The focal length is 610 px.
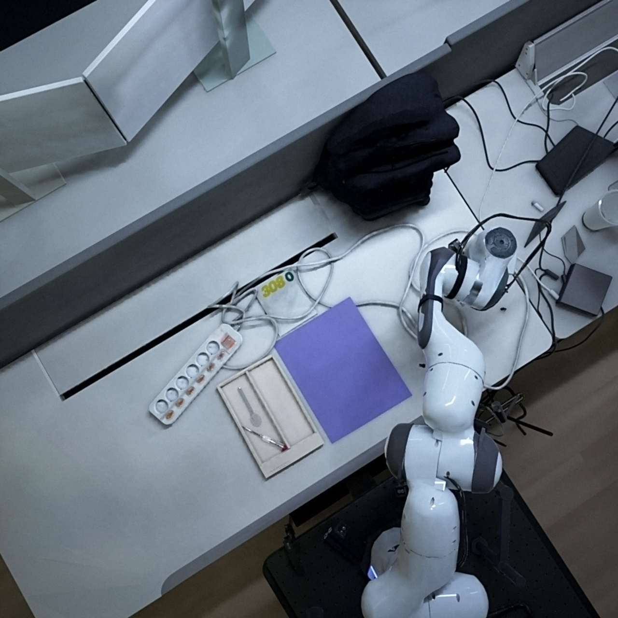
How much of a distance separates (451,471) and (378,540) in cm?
55.3

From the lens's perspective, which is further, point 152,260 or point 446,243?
point 446,243

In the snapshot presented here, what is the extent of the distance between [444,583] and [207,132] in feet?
4.329

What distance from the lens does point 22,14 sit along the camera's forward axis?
2034 millimetres

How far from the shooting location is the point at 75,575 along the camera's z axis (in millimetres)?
1607

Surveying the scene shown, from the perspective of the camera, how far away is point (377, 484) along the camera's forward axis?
5.404ft

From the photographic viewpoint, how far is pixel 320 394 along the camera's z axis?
1.681 metres

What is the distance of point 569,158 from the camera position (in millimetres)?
1755

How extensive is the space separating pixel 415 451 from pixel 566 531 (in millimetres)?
1591

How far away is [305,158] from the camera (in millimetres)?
1511

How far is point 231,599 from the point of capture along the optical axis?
90.42 inches

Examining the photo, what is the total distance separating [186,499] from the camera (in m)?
1.639

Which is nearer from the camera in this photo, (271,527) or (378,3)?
(378,3)

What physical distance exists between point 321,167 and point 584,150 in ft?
2.629

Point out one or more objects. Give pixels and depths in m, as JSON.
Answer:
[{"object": "flat grey polygon", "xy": [569, 248], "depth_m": 1.749}, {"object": "light grey cable", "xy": [415, 262], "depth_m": 1.705}, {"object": "cream divided box", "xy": [283, 412], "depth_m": 1.673}, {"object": "white power strip", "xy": [176, 400], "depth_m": 1.628}, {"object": "long grey panel", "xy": [579, 34], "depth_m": 1.771}, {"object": "purple sheet", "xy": [334, 371], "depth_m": 1.689}]

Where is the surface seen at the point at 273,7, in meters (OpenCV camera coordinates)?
(-0.107, -0.899, 1.810)

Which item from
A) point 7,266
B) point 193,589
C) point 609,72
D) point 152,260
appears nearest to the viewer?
point 152,260

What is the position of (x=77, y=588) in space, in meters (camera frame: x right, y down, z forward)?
(-0.611, 0.739, 1.603)
